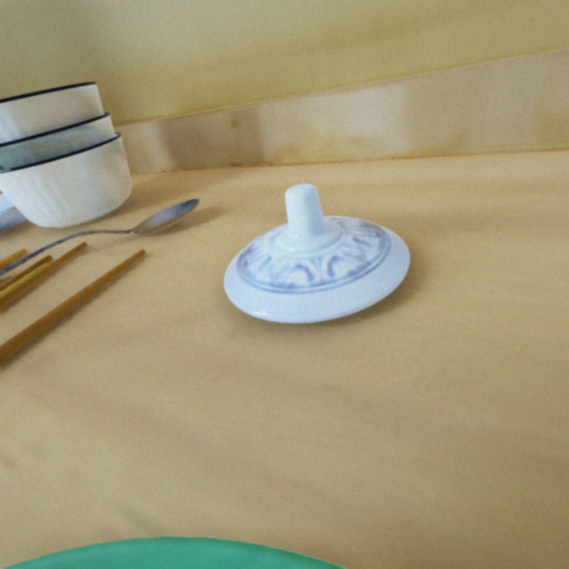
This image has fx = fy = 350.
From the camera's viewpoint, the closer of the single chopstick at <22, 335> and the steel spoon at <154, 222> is the single chopstick.
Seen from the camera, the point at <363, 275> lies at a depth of 5.5 in.
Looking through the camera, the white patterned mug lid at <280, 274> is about 5.8 in away.
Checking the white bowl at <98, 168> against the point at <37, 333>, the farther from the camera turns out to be the white bowl at <98, 168>.
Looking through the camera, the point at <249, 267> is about 6.3 in away.
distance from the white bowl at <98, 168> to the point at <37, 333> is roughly 7.1 in
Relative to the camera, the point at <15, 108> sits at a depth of 10.0 in.
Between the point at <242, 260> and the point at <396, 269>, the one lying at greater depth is the point at <242, 260>.
